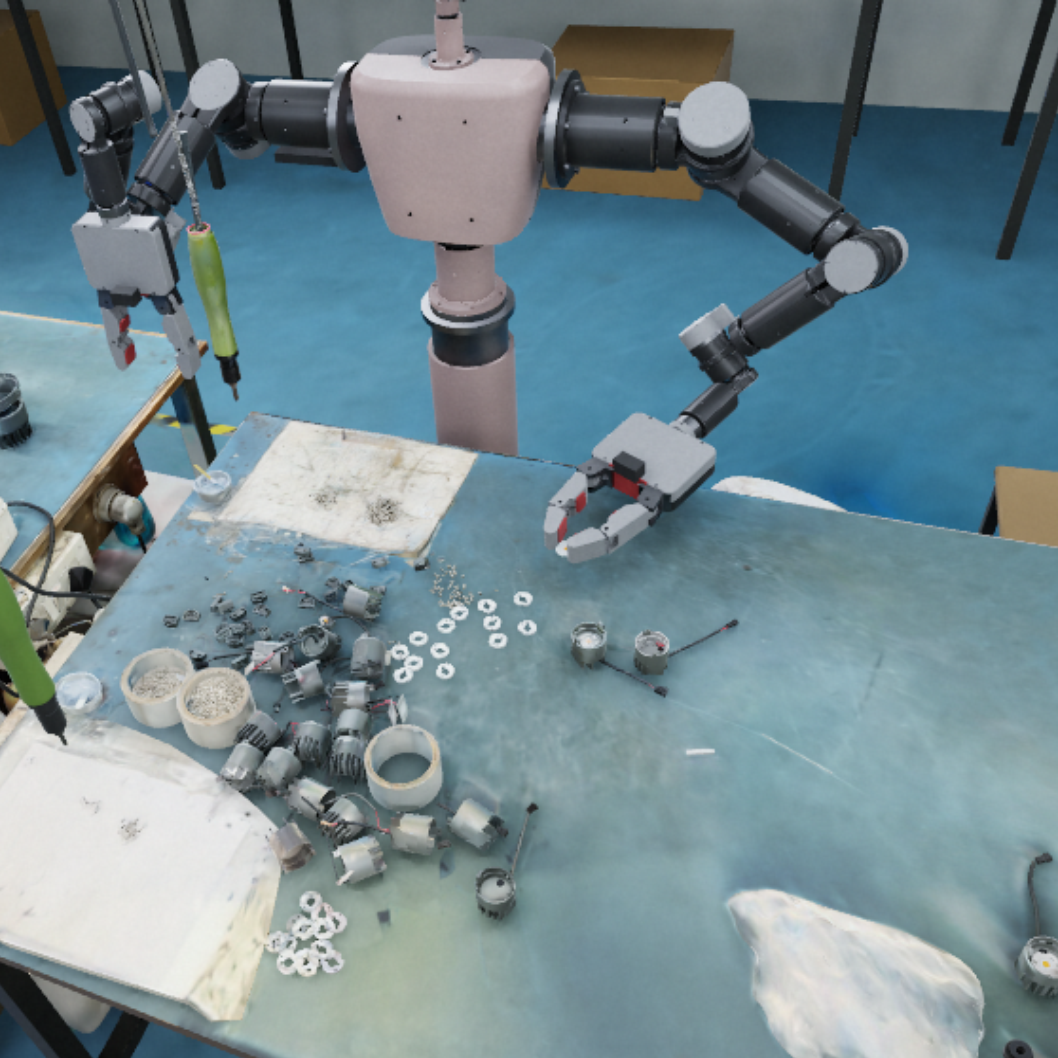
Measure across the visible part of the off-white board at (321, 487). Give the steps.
Actual size ≈ 35.4 cm
Edges: (241, 484), (456, 493)
Apparent size = √((456 − 241)² + (493 − 484)²) = 215 px
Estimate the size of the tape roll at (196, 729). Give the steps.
Actual size ≈ 11.0 cm
Edges: (209, 667), (223, 748)
Apparent size = √((223 − 209)² + (748 − 667)²) = 82 px
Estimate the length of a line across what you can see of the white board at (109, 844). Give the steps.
Actual size ≈ 31.2 cm
Edges: (65, 964), (149, 736)
Apparent size = √((149 − 65)² + (964 − 736)²) = 243 px
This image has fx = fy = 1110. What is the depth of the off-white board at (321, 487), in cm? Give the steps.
Distance = focal length × actual size ÷ apparent size = 1110 × 35.4 ÷ 215 = 182.8 cm
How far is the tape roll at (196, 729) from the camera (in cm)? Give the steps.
Distance = focal length × actual size ÷ apparent size = 1110 × 11.0 ÷ 82 = 148.9 cm
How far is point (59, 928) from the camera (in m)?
1.279
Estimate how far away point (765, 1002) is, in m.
1.130
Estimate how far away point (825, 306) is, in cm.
154.1
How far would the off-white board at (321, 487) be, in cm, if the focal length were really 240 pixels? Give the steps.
Distance = focal length × actual size ÷ apparent size = 240 × 35.4 ÷ 215 = 39.5 cm
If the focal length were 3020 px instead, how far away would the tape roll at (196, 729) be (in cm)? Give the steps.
Distance = focal length × actual size ÷ apparent size = 3020 × 11.0 ÷ 82 = 405.1 cm
